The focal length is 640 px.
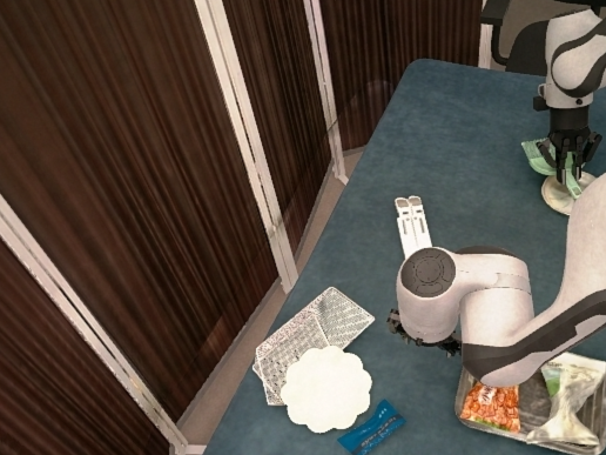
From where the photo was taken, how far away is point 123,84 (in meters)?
1.30

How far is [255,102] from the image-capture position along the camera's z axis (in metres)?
1.73

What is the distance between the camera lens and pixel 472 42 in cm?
232.8

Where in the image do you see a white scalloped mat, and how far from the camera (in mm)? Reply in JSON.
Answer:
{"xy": [318, 389], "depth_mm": 1218}

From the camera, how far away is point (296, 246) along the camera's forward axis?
87.95 inches

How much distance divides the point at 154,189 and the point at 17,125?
0.40 m

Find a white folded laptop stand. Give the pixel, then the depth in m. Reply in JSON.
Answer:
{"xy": [410, 209], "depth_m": 1.448}

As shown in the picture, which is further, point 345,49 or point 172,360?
point 345,49

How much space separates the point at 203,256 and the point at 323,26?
0.87 meters

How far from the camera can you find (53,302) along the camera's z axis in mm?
1292

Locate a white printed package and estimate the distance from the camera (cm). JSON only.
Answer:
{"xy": [573, 375], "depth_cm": 112.3}

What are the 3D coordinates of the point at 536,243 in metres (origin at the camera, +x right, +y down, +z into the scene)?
(0.501, 0.035, 1.355)

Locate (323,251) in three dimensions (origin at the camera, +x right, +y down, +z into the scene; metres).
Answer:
(0.046, 0.053, 1.433)

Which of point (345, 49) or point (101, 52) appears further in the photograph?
point (345, 49)

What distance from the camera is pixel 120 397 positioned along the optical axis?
1548 mm

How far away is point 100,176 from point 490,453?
917 mm

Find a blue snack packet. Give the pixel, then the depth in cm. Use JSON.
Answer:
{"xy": [390, 420], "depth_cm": 114.5}

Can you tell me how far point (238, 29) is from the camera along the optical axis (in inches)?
61.98

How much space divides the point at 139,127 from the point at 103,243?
261 millimetres

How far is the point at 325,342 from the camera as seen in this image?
4.209 feet

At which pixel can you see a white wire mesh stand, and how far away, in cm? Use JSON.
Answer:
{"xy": [269, 352], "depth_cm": 128.5}

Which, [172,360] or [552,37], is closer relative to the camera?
[552,37]
